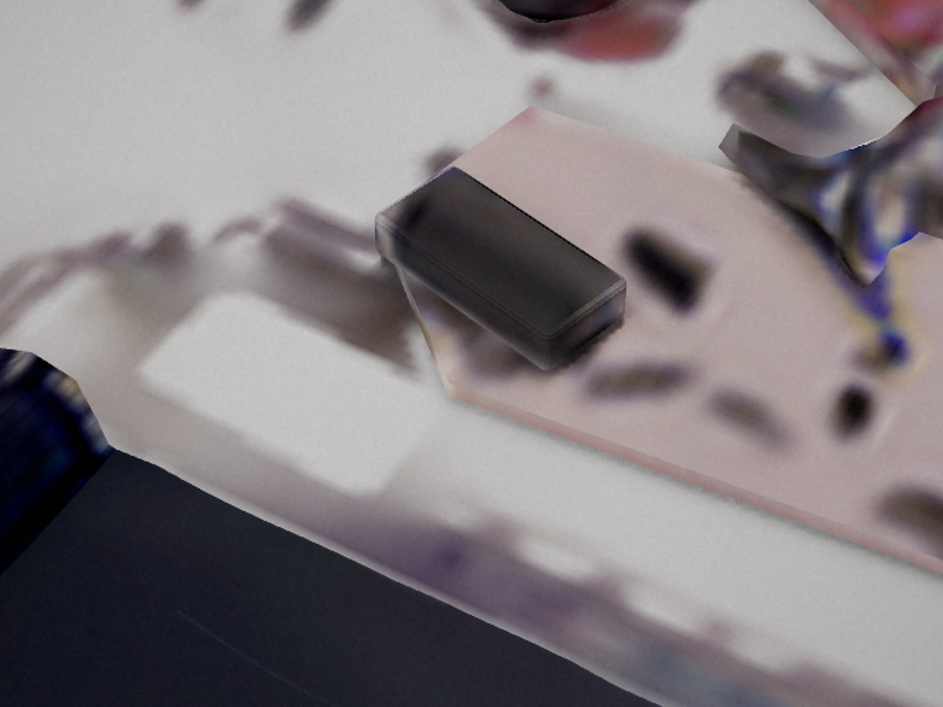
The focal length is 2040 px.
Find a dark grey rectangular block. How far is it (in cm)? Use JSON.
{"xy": [520, 297], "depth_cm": 91.6}
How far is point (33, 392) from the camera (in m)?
0.851
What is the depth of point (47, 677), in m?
0.778
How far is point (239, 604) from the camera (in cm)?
80.5
